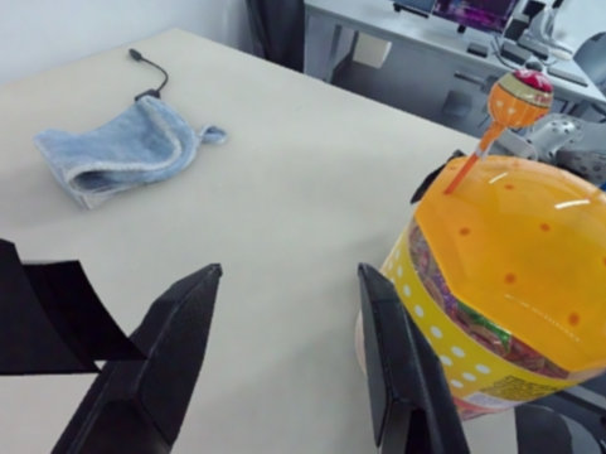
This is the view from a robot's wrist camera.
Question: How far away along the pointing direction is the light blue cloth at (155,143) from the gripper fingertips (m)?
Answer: 0.336 m

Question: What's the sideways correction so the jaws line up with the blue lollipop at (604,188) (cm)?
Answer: 18.4 cm to the right

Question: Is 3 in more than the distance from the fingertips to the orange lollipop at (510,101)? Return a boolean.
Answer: false

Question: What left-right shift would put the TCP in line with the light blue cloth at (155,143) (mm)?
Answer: 225 mm to the left

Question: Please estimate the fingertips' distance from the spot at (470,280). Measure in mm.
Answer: 95 mm

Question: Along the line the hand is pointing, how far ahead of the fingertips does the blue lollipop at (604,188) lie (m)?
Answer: 0.081 m

